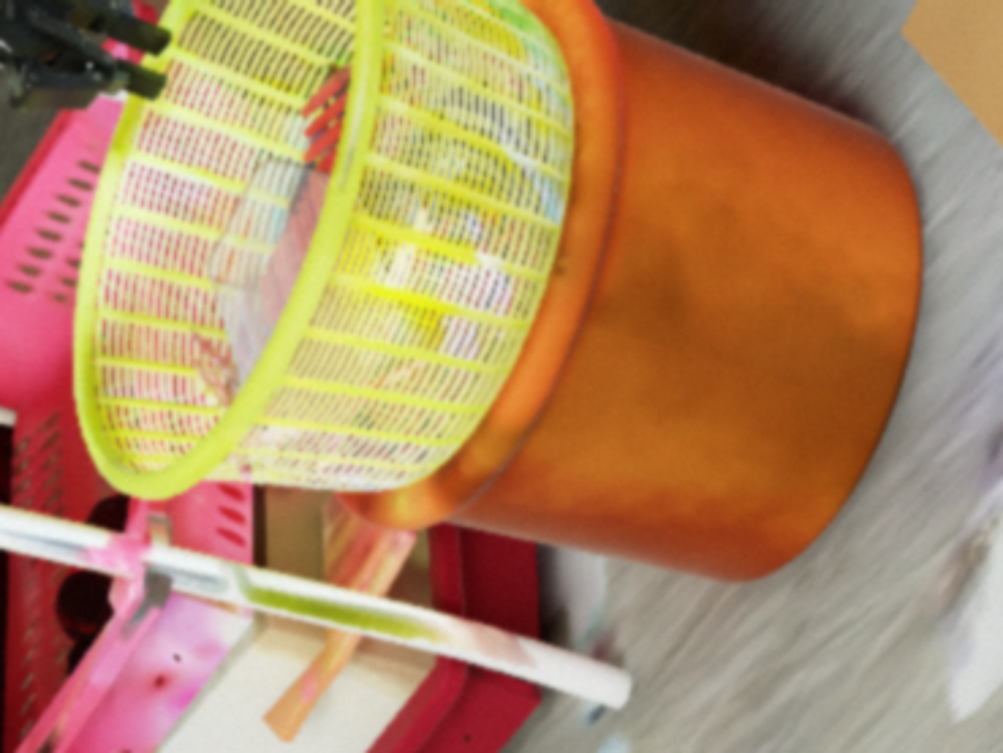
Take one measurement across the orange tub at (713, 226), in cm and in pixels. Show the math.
Actual size ≈ 32.6 cm
Opposite edges: (574, 551), (753, 79)
Size in the image = sqrt((753 - 574)^2 + (551 - 79)^2) = 505 px
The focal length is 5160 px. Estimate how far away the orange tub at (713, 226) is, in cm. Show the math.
Depth = focal length * actual size / size in the image = 5160 * 32.6 / 505 = 333.1 cm
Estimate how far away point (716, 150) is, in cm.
326.4
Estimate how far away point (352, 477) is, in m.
3.263
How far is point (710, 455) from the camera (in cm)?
327.9
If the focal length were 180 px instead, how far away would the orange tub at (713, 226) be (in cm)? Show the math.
Depth = focal length * actual size / size in the image = 180 * 32.6 / 505 = 11.6 cm
